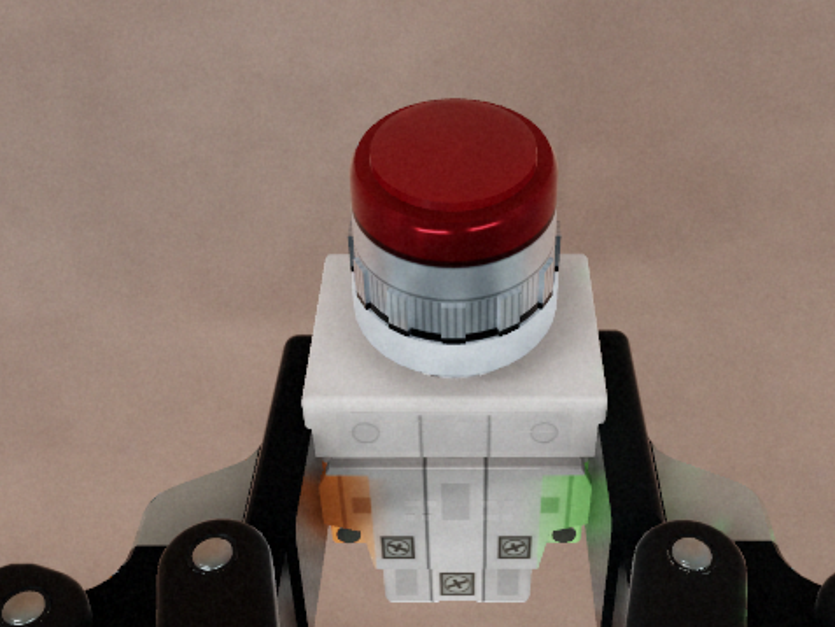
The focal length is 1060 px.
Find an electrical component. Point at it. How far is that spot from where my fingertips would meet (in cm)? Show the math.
Where the fingertips would meet: at (457, 374), depth ≈ 15.7 cm
Electrical component: at (505, 389), depth ≈ 13.1 cm
Forward = object depth − fingertip depth = 13.1 − 15.7 = -2.6 cm
Right of the fingertips ≈ 0.6 cm
Down from the fingertips ≈ 0.0 cm
Distance = √(forward² + right² + down²) = √((-2.6)² + 0.6² + 0.0²) = 2.7 cm
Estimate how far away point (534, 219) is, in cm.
12.0
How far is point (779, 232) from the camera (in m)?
0.208
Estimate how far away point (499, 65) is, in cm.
19.0
